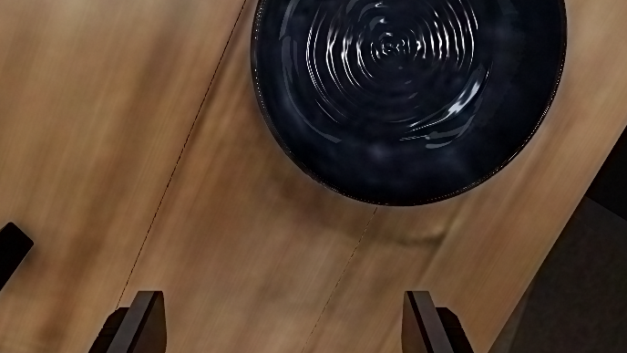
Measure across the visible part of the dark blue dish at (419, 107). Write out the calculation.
Actual span ≈ 20.1 cm
Opposite edges: (250, 62), (563, 62)
Span in pixels = 563 - 250 = 313 px
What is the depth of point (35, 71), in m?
0.408
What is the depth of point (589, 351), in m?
1.175
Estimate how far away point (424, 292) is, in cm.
18.3
